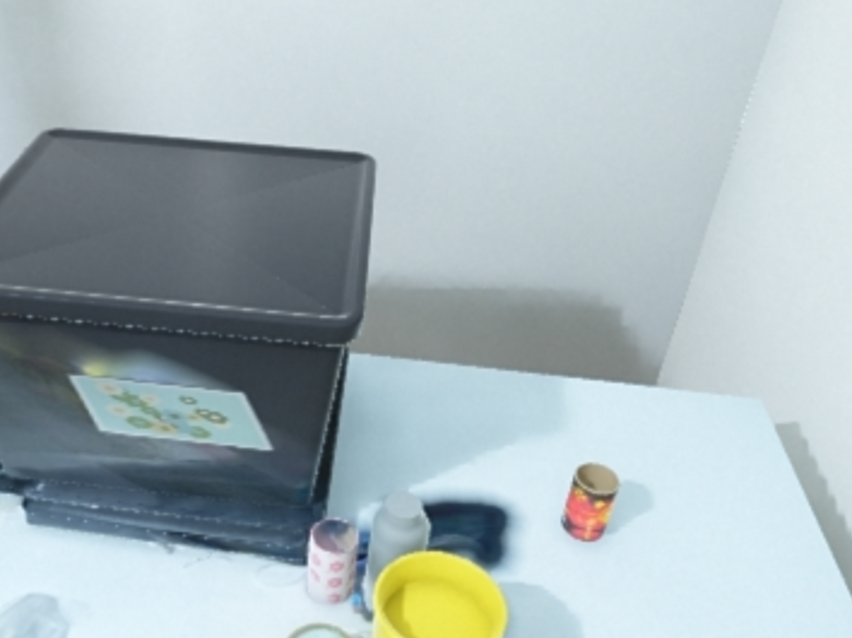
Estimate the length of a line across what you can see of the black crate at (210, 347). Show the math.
Physical size ≈ 51.9 cm
Opposite edges: (122, 488), (154, 134)
Size in the image = √((154 - 122)² + (488 - 134)²) = 355 px
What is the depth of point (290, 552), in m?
1.25
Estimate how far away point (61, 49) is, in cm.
238.4
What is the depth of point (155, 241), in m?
1.15
